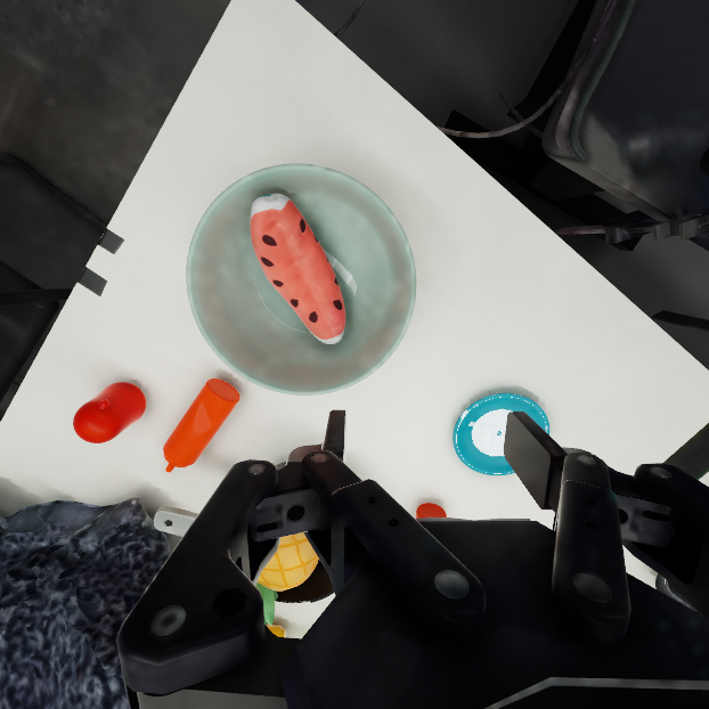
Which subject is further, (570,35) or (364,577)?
(570,35)

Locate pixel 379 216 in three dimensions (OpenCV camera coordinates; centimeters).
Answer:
(1.8, -10.0, 27.6)

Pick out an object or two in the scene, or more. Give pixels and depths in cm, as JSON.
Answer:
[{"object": "orange red squeeze bottle", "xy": [184, 438], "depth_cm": 37.1}, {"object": "watermelon slice toy", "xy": [304, 260], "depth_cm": 29.9}, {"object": "red toy vegetable", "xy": [109, 409], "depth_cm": 34.8}]

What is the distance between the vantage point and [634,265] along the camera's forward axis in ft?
3.672

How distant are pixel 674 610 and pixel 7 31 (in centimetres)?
151.7

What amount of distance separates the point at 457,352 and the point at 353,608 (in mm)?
335

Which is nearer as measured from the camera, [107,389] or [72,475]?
[107,389]

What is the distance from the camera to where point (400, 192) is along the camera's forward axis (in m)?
0.343

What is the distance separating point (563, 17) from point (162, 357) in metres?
1.064

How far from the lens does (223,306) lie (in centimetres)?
31.0

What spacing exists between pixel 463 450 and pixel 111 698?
14.38 inches

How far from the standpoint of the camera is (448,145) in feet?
1.090

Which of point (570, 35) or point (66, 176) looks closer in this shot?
point (570, 35)

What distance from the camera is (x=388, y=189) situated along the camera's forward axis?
0.342 m

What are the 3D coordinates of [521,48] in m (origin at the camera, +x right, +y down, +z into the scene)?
(0.422, -0.775, 0.963)

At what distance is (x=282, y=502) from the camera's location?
110 millimetres

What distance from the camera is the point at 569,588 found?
0.223ft

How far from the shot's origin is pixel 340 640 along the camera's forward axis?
0.066m
